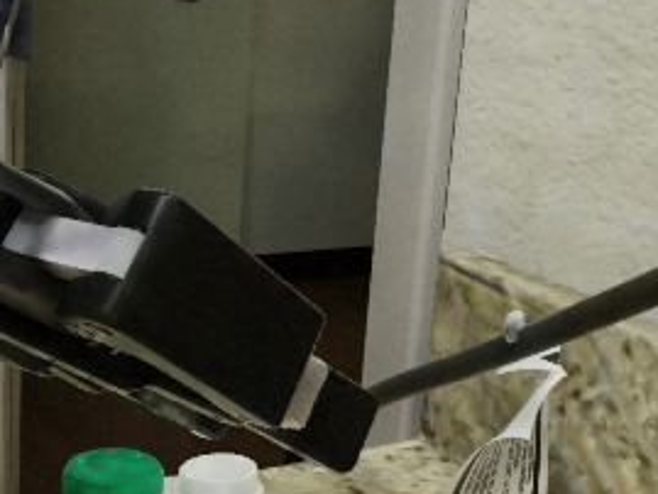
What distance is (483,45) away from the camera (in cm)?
44.6

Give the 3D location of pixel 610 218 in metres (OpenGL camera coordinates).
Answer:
(0.095, 0.010, -0.396)

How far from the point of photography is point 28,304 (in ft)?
0.792

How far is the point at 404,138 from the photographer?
476 millimetres

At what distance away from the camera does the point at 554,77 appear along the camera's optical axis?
1.360 feet

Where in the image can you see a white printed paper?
(500,490)

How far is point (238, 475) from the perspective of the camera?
1.345 feet

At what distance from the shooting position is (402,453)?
17.86 inches

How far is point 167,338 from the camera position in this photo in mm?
220

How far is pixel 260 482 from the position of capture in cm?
41.2

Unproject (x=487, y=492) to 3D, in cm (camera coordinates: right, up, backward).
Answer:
(5.0, -7.8, -37.2)
